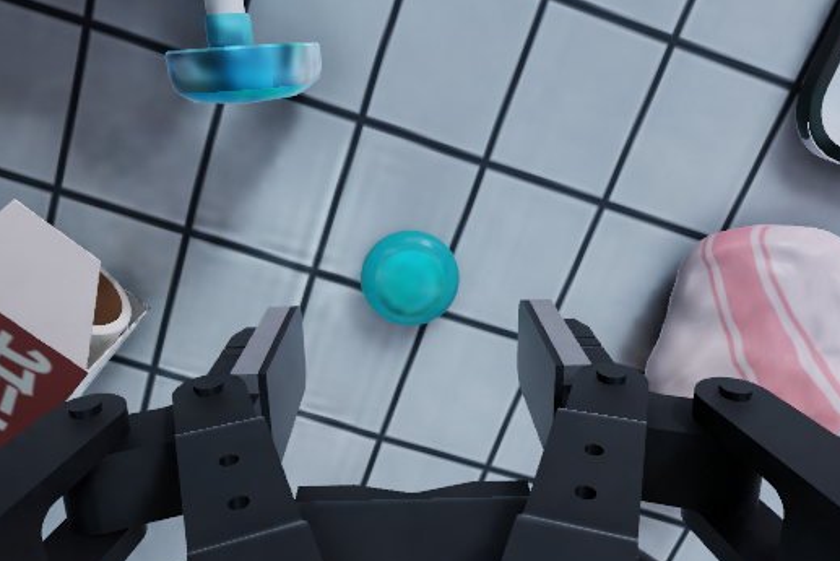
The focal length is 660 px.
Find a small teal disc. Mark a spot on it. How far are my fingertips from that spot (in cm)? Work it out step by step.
Where the fingertips would meet: at (410, 346), depth ≈ 15.4 cm
Small teal disc: at (400, 260), depth ≈ 18.8 cm
Ahead = object depth - fingertip depth = 18.8 - 15.4 = 3.4 cm
Right of the fingertips ≈ -0.3 cm
Down from the fingertips ≈ -2.0 cm
Straight-line distance = √(ahead² + right² + down²) = √(3.4² + (-0.3)² + (-2.0)²) = 4.0 cm
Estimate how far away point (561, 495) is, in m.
0.075
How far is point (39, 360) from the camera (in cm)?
15.8
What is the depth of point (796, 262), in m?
0.182
